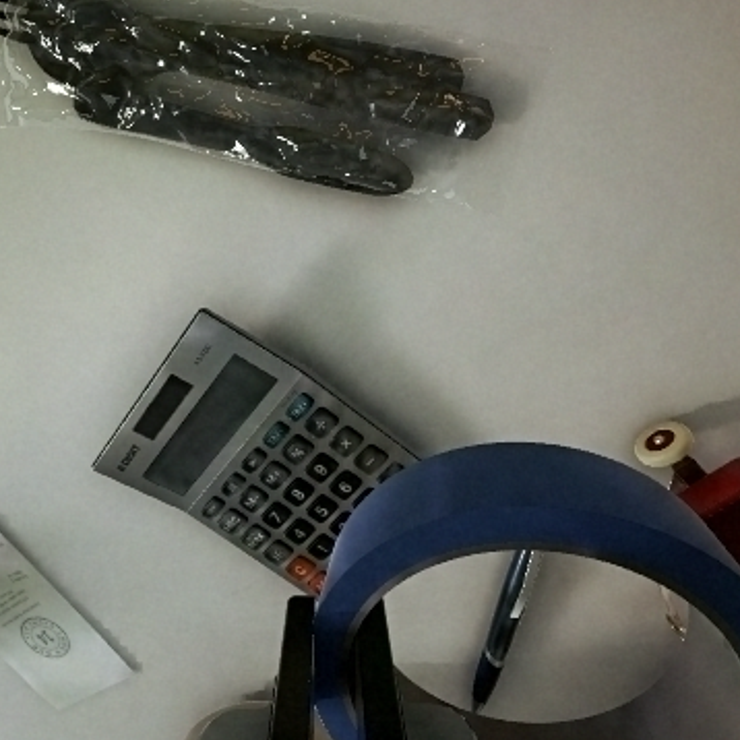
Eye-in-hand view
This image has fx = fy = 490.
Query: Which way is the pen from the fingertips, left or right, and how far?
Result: Right by 8.7 cm
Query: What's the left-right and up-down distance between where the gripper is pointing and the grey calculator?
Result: Left by 3.1 cm, up by 1.1 cm
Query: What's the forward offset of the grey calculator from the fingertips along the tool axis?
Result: 10.6 cm
